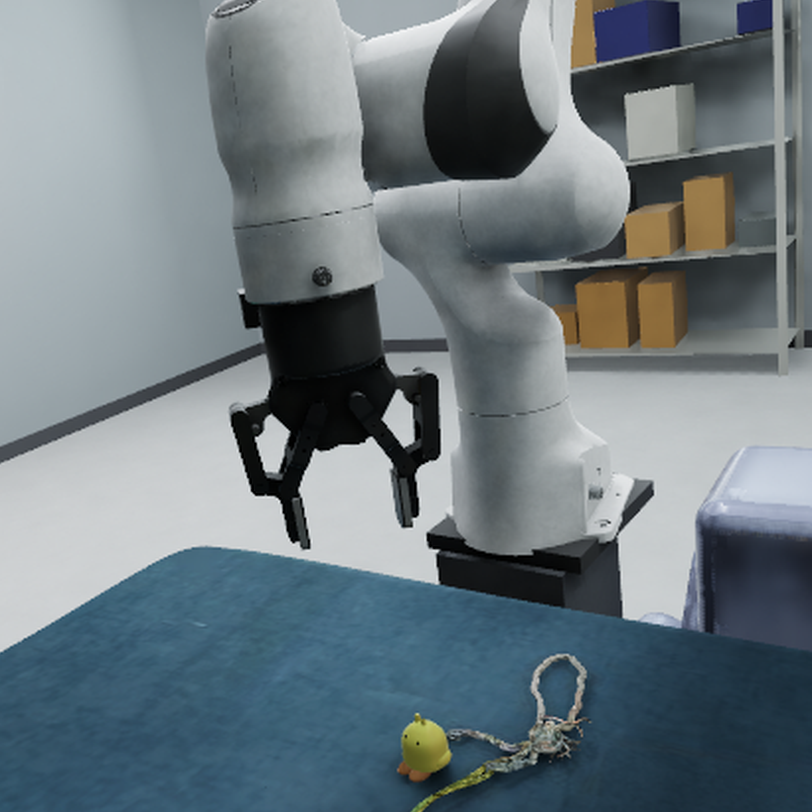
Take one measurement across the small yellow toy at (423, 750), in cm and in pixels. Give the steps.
Real size ≈ 3.9 cm
Edges: (409, 776), (438, 725)
Apparent size = √((438 - 409)² + (776 - 725)²) = 59 px
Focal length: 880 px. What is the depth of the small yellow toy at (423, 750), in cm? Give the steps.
Distance = focal length · real size / apparent size = 880 · 3.9 / 59 = 58.2 cm
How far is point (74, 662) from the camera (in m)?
0.82
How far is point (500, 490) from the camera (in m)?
0.86
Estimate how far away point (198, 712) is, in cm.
71.1
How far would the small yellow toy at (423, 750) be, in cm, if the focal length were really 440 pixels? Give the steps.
Distance = focal length · real size / apparent size = 440 · 3.9 / 59 = 29.1 cm
